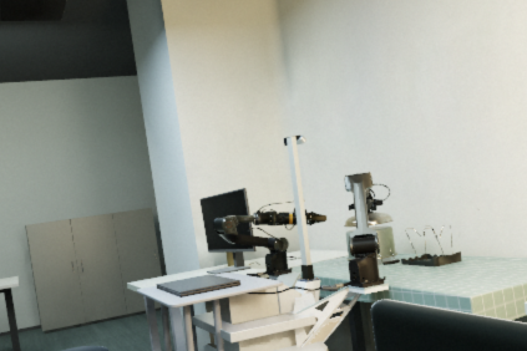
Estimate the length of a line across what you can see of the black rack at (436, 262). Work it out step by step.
Actual size ≈ 23.6 cm
Edge pixels: (401, 258), (462, 258)
Size in pixels = 462 - 401 = 61 px
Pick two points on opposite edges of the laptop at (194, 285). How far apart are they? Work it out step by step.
Actual size ≈ 24.8 cm
Edge pixels: (165, 291), (232, 278)
Size in pixels = sqrt((232 - 165)^2 + (291 - 278)^2) = 68 px
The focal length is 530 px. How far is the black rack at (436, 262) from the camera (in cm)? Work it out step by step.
Distance from the camera = focal length * actual size / size in pixels = 530 * 23.6 / 61 = 205.0 cm
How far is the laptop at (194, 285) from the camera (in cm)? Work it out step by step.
Distance from the camera = focal length * actual size / size in pixels = 530 * 24.8 / 68 = 193.3 cm
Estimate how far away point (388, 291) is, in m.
1.82
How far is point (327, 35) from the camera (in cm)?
288.1
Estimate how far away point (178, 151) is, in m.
3.24
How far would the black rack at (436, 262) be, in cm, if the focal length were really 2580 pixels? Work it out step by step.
Distance from the camera = focal length * actual size / size in pixels = 2580 * 23.6 / 61 = 998.2 cm
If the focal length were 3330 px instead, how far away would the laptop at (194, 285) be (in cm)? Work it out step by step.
Distance from the camera = focal length * actual size / size in pixels = 3330 * 24.8 / 68 = 1214.5 cm
